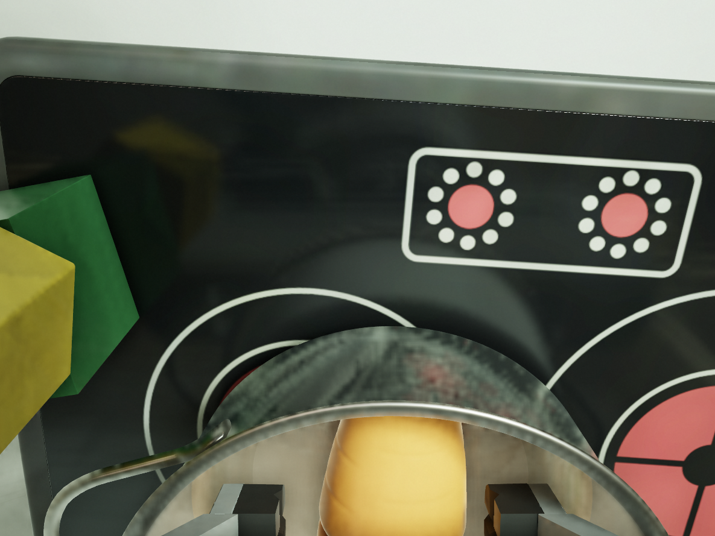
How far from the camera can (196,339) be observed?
0.17 m

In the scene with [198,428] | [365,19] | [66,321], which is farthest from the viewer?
[198,428]

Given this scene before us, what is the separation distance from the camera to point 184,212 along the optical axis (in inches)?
6.19

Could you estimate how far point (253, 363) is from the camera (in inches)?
6.76

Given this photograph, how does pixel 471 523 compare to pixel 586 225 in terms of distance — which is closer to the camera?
pixel 586 225

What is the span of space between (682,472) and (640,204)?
0.265ft

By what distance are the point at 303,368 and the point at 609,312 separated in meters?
0.08

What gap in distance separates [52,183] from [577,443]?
13.0cm

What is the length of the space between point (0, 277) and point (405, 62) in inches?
3.64

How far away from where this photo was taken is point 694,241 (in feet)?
0.51

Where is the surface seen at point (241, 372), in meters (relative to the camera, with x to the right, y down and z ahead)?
(-0.031, 0.028, 0.173)

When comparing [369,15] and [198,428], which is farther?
[198,428]

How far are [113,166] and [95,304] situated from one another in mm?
33

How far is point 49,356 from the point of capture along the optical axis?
119 mm

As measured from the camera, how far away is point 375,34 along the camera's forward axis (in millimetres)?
144

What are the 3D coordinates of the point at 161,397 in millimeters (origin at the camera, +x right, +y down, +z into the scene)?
(-53, 35, 176)

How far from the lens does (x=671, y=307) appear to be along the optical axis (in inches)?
6.38

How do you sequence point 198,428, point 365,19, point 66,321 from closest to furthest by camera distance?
point 66,321 < point 365,19 < point 198,428

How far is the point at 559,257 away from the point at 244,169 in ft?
0.26

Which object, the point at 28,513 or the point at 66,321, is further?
the point at 28,513

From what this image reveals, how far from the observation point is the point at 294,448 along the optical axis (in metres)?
0.18

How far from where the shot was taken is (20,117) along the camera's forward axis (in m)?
0.15

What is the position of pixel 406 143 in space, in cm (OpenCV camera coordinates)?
(1.1, -2.9, 14.9)
